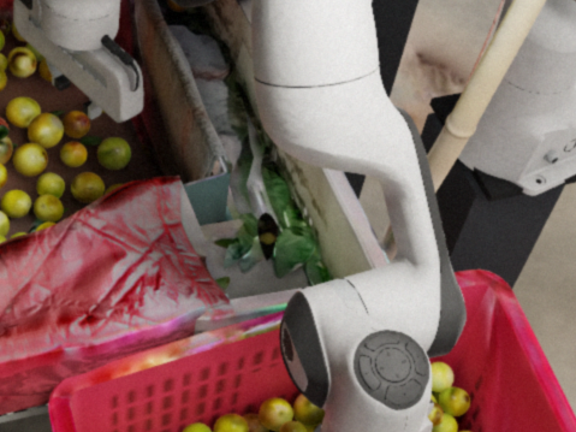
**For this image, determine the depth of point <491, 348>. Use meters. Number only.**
1.34

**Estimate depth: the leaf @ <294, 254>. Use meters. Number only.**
1.42

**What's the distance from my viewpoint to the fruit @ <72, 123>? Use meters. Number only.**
1.45

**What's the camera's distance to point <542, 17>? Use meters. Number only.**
1.28

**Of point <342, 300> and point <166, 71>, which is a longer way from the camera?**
point <166, 71>

